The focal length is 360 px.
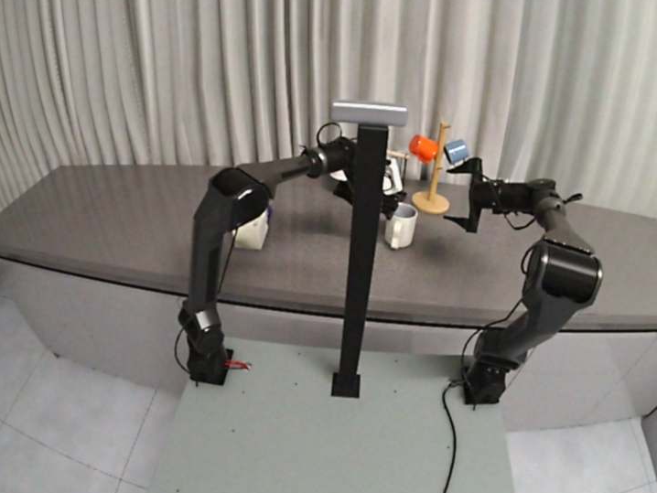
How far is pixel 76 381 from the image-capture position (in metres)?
1.404

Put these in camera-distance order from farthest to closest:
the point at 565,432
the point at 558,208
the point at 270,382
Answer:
the point at 565,432 → the point at 270,382 → the point at 558,208

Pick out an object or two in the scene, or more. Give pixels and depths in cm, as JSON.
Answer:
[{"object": "cup", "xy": [397, 237], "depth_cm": 92.6}, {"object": "wooden mug tree", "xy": [436, 203], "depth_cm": 115.8}]

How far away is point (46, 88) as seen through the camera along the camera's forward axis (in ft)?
4.007

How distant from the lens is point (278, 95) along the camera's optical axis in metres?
1.179

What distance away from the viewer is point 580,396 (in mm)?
1048

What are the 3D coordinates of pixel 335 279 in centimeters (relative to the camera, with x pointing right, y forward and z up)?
(1.7, 86.8, -8.0)

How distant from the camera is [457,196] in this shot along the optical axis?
48.65 inches

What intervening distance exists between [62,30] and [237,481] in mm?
1783

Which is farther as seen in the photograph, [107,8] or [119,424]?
[119,424]

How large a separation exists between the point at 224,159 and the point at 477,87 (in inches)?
41.06

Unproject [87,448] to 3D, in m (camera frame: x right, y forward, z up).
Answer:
(-1.055, 1.142, -0.897)

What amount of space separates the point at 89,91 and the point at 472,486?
183.9 cm

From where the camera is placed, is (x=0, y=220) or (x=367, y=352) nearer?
(x=367, y=352)

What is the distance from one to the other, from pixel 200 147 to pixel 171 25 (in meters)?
0.529

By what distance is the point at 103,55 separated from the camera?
3.607 feet

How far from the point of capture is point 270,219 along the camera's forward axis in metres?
1.077

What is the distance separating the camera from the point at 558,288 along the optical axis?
1.261ft
